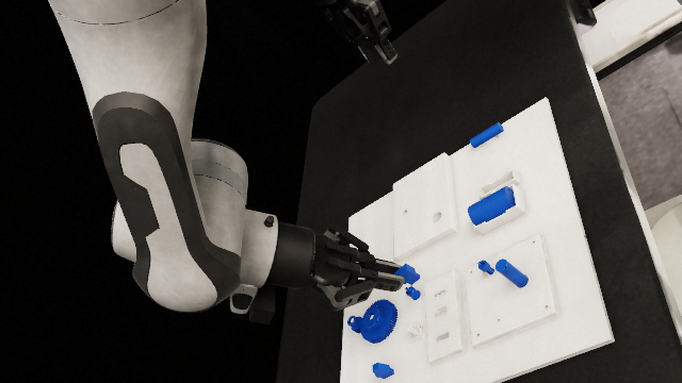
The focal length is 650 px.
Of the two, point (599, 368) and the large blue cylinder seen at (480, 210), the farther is the large blue cylinder seen at (480, 210).
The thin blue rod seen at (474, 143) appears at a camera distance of 944 millimetres.
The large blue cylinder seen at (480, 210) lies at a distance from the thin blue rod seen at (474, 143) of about 150 millimetres.
